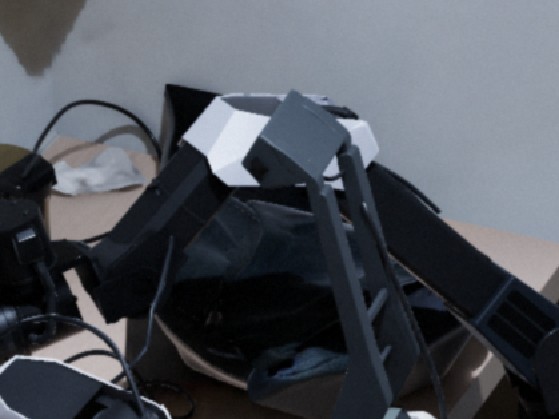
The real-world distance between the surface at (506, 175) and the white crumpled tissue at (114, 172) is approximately 0.40 metres.
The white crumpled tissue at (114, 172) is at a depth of 3.83 metres.
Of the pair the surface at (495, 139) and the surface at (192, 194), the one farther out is the surface at (495, 139).
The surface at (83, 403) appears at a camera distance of 2.76 metres.
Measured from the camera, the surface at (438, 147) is 3.73 metres away.
